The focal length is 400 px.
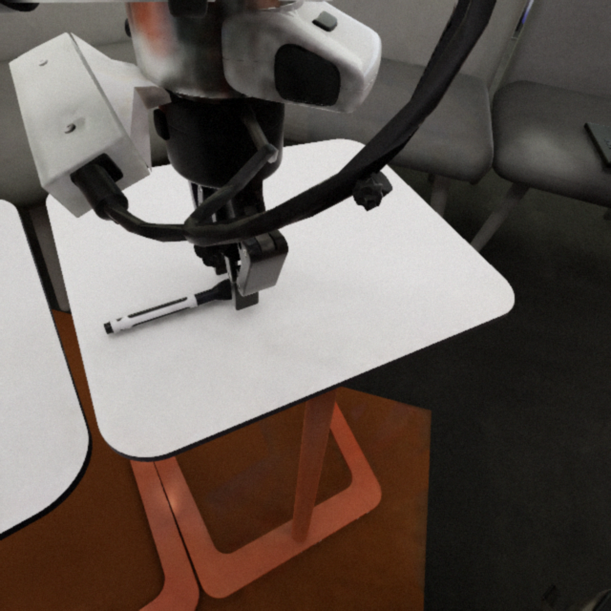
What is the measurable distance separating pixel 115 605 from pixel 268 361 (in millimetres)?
684

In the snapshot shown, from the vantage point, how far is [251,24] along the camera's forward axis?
0.173m

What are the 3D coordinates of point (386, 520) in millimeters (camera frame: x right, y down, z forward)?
(169, 451, 835)

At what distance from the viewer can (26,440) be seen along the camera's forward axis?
26.7 centimetres

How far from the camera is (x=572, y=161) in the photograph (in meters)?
1.023

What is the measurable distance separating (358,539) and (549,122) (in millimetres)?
1210

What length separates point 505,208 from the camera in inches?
48.67

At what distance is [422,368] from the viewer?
109.6cm

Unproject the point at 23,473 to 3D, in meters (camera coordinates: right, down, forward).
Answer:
(-0.179, 0.107, 0.254)

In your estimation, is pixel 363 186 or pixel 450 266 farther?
pixel 450 266

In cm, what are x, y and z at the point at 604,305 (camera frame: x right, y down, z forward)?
(100.2, -0.2, 133.6)

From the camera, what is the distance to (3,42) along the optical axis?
3.462 feet

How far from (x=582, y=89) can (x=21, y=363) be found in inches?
67.88

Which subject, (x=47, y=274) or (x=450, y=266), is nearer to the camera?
(x=450, y=266)

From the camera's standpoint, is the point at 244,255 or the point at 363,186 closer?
the point at 363,186

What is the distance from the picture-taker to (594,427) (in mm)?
1029

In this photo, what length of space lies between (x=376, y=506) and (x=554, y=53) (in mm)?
1480

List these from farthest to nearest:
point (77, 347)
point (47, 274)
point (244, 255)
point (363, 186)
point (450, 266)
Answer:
point (47, 274)
point (77, 347)
point (450, 266)
point (244, 255)
point (363, 186)

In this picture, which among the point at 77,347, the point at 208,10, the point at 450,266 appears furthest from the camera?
the point at 77,347

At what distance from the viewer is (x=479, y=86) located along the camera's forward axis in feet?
4.249

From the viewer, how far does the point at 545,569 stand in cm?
80.5

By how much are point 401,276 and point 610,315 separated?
1.271 metres

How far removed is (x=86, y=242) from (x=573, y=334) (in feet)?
4.425
